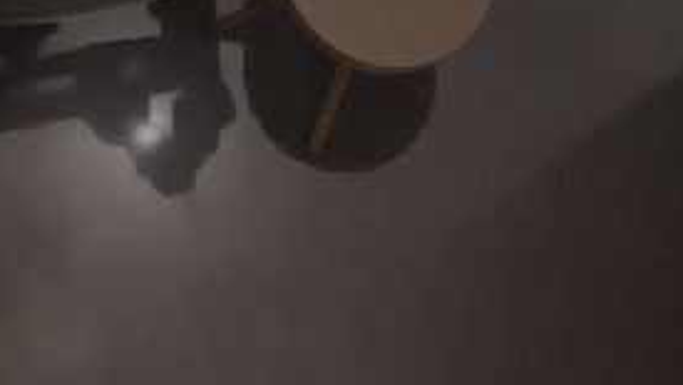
From the camera, how far is the point at 639,53?

6.4 feet

In this picture, how far from the camera is the point at 560,50?

6.3 feet

In this picture, how far from the camera is the point at 194,376?

5.4 feet

Find out if the point at 651,167 is farther than 20 feet from the camera

No

